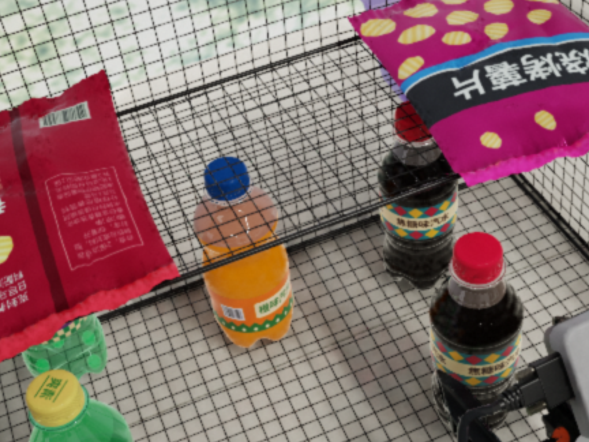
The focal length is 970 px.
the magenta chip bag @ (x=507, y=47) z distance from camera (meters): 0.575
measured depth of the red chip bag @ (x=15, y=261) (meters): 0.494
the spot at pixel (x=187, y=434) depth value (meters): 0.672
more distant: the spot at pixel (x=510, y=210) or the spot at pixel (x=567, y=329): spot at pixel (x=510, y=210)
the black wire rack @ (x=175, y=292) depth (meters): 0.762
camera range to the spot at pixel (x=100, y=232) (meters): 0.506
shallower of the spot at pixel (x=168, y=302) and the spot at pixel (x=546, y=366): spot at pixel (x=546, y=366)
the spot at pixel (x=333, y=299) camera depth (meters): 0.741
